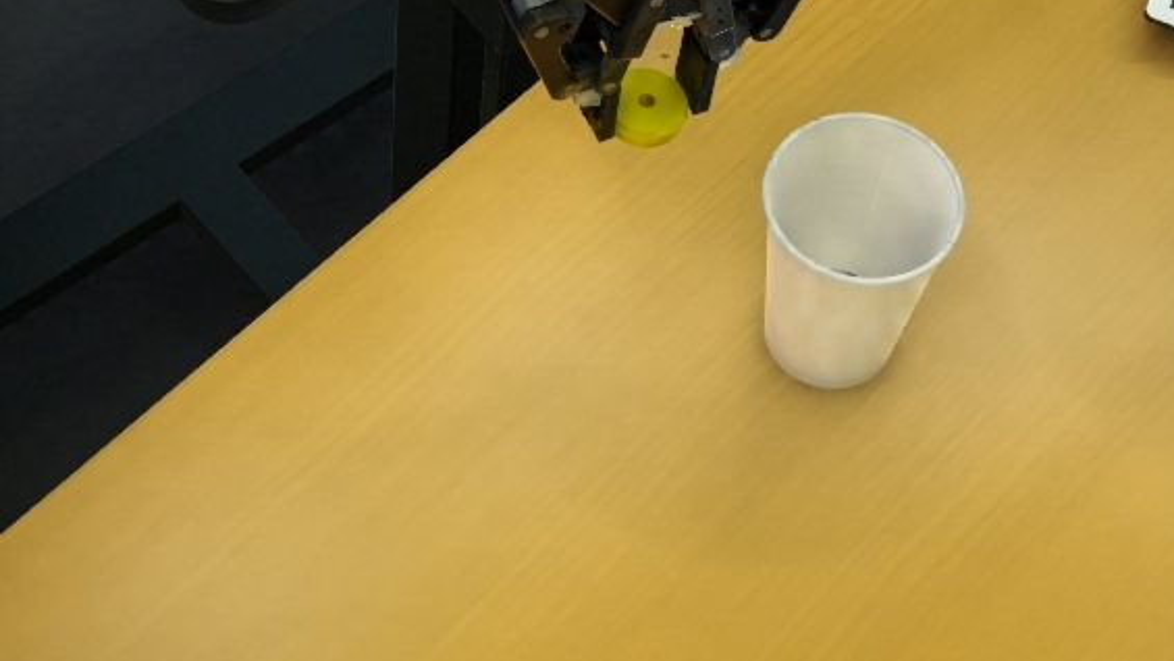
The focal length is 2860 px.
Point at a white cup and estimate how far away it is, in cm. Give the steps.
Location: (861, 273)
Endpoints: (862, 112), (867, 380)
Size in pixels = √((867 - 862)² + (380 - 112)²) = 268 px
Physical size ≈ 12.6 cm
Distance from the camera = focal length × physical size / size in pixels = 2860 × 12.6 / 268 = 134.5 cm
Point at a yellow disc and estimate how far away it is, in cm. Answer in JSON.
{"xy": [651, 109], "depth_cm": 122.9}
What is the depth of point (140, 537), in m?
1.21
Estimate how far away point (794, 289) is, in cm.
124.0
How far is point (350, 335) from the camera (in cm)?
128.4
